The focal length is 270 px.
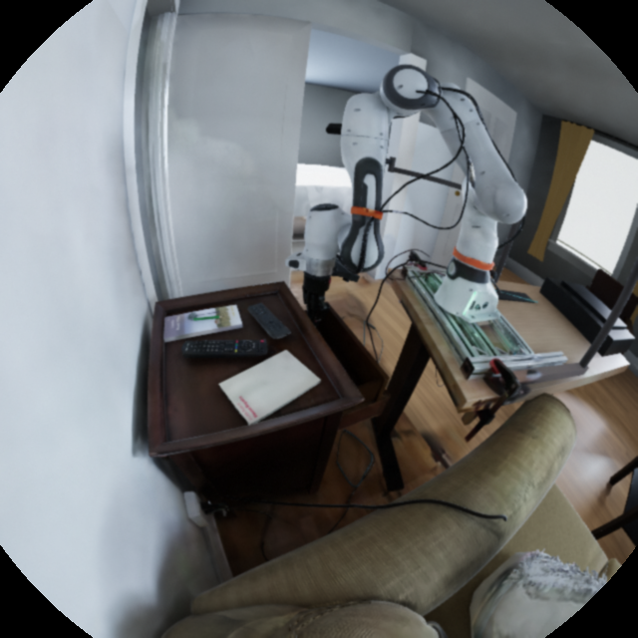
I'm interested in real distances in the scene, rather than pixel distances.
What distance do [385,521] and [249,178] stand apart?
1.797 meters

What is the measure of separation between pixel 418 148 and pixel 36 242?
236.7 cm

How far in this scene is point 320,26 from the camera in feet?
3.310

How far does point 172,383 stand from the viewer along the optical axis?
52.9 cm

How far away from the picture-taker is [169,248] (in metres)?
1.467

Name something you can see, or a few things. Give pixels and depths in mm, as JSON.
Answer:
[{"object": "black remote", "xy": [196, 346], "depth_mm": 596}, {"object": "lavender book", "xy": [180, 329], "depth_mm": 656}, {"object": "white book", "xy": [267, 383], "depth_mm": 556}]

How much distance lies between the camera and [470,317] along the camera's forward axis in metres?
0.658

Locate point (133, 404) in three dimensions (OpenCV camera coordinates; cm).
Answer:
(-38.7, 17.7, 44.8)

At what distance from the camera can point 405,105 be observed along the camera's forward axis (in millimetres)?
395

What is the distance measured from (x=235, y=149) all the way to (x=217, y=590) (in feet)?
6.156

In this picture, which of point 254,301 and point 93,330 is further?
point 254,301

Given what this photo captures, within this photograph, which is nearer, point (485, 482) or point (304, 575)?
point (304, 575)

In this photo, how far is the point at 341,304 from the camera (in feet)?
6.756

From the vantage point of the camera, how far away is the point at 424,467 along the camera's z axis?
1.046 m

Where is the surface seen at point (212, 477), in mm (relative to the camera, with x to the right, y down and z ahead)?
(-261, 389, 549)

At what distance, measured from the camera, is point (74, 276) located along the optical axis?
27.8 centimetres

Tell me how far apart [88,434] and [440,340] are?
75.4cm

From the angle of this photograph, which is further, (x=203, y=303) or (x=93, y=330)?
(x=203, y=303)
